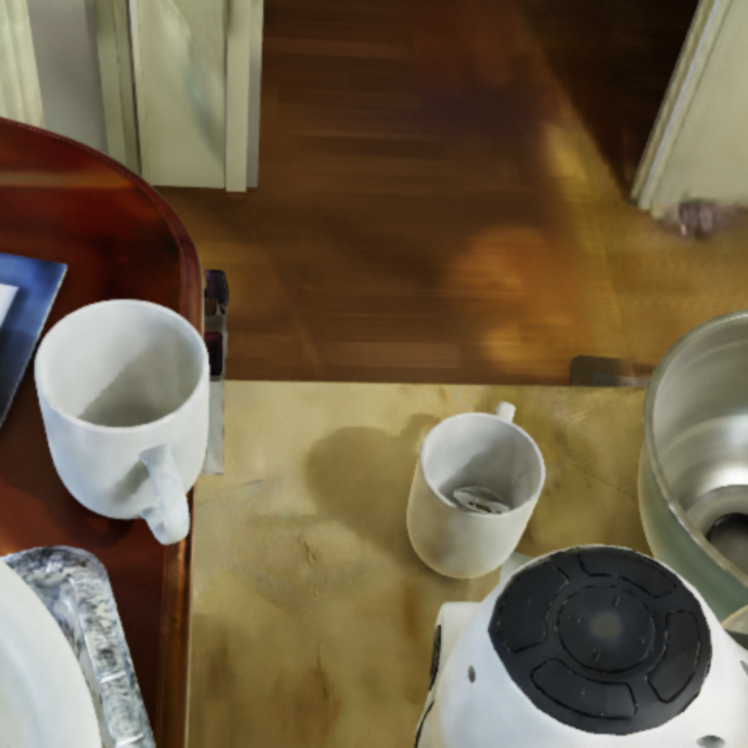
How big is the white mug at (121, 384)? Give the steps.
Actual span ≈ 11.4 cm
Edges: (121, 299), (121, 518)
Span in pixels = 518 - 299 = 219 px
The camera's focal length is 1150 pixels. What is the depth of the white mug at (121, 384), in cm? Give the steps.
Distance = focal length * actual span / span in pixels = 1150 * 11.4 / 219 = 59.9 cm
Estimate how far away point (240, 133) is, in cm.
221.3
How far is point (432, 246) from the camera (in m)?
2.310
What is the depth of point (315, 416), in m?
0.878
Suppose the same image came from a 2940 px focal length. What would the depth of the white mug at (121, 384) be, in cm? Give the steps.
Distance = focal length * actual span / span in pixels = 2940 * 11.4 / 219 = 153.0 cm
